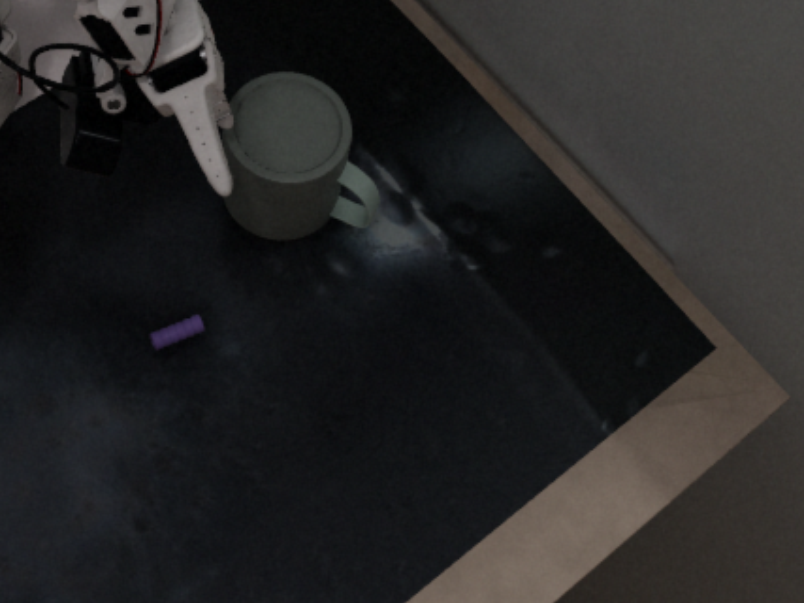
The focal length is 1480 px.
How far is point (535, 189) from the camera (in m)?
1.11
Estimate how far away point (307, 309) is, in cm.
105.0
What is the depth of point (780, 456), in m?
1.12
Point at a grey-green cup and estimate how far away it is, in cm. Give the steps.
Location: (298, 155)
Endpoints: (274, 73), (309, 237)
Span in the image = √((309 − 274)² + (237 − 73)²) = 168 px
Physical span ≈ 12.3 cm
Depth = focal length × physical span / span in the image = 1480 × 12.3 / 168 = 108.4 cm
